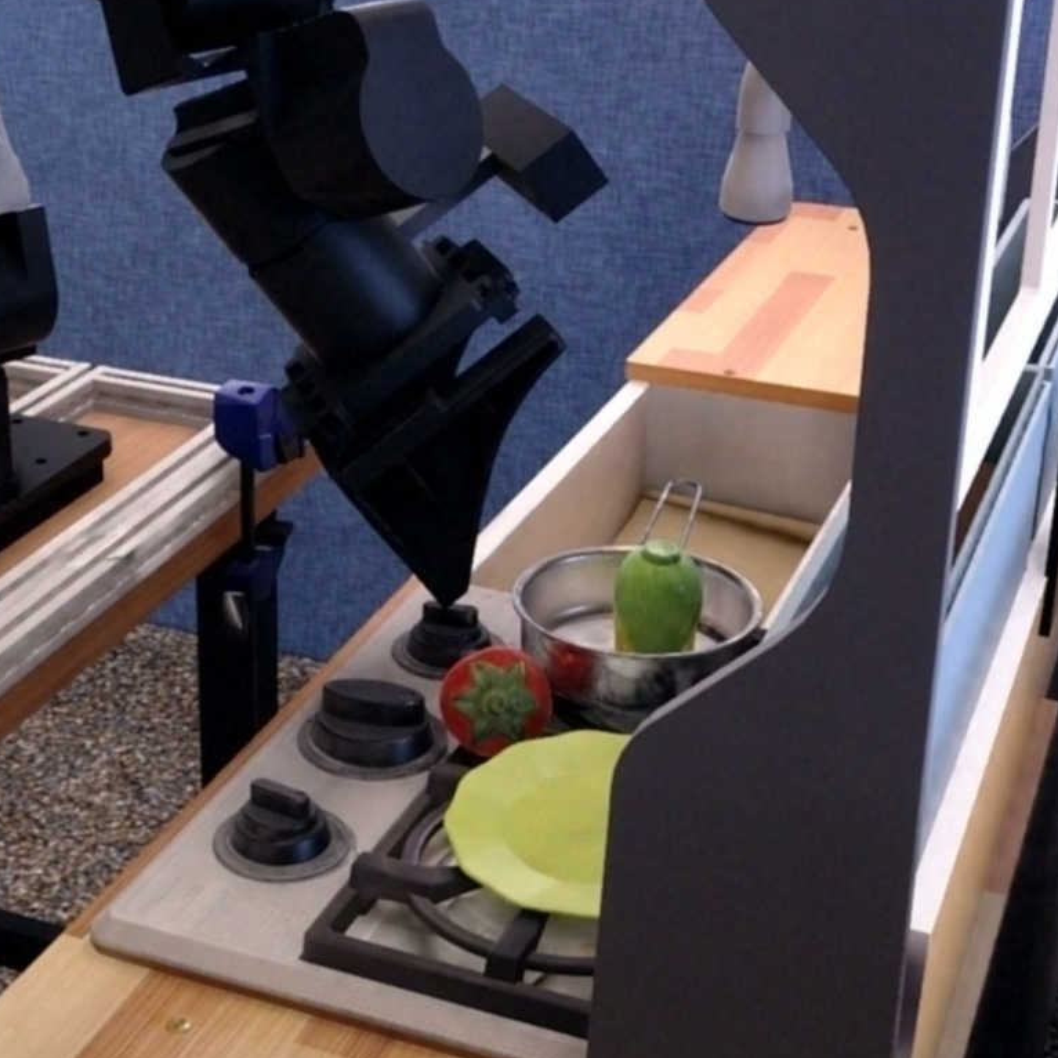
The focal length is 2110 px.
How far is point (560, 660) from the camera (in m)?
0.801
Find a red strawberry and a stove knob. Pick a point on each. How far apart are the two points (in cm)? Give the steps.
Red strawberry: at (507, 680), depth ≈ 77.5 cm
Stove knob: at (388, 735), depth ≈ 79.8 cm
Gap in the image plane ≈ 5.0 cm
Depth gap = 79.8 − 77.5 = 2.3 cm
Total distance = √(gap in the image plane² + depth gap²) = √(5.0² + 2.3²) = 5.5 cm
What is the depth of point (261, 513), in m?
1.099
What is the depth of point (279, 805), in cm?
73.9
